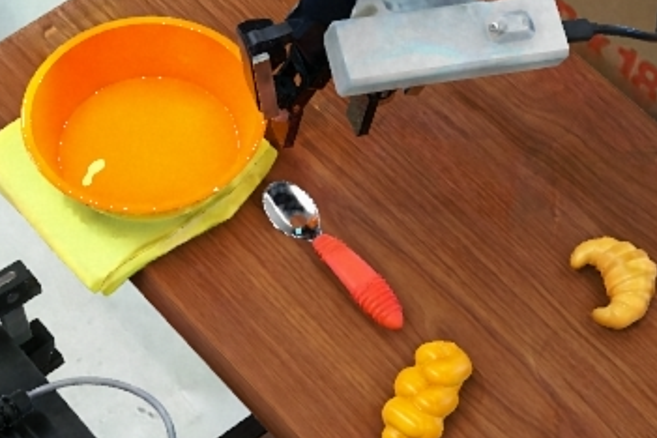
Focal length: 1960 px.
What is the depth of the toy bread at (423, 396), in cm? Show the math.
Real size ~ 3.9 cm
Edge pixels: (395, 382), (452, 411)
Apparent size = sqrt((452 - 395)**2 + (411 - 382)**2) = 64 px
Depth = focal length * real size / apparent size = 1960 * 3.9 / 64 = 119.4 cm
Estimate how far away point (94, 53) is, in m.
1.329
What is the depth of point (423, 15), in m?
1.051
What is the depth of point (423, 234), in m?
1.281
